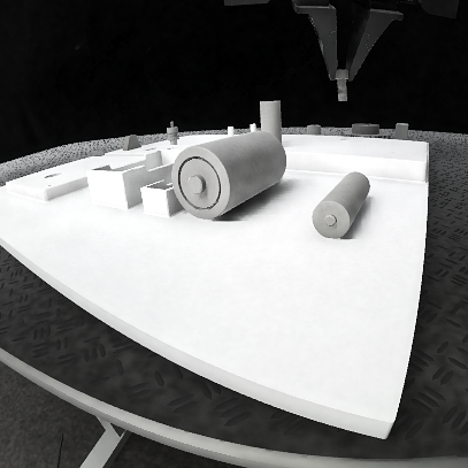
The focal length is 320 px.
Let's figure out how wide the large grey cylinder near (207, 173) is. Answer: 3.1 centimetres
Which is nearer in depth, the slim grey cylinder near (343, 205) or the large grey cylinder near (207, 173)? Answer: The slim grey cylinder
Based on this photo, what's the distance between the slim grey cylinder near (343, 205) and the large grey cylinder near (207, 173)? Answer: 5.7 centimetres
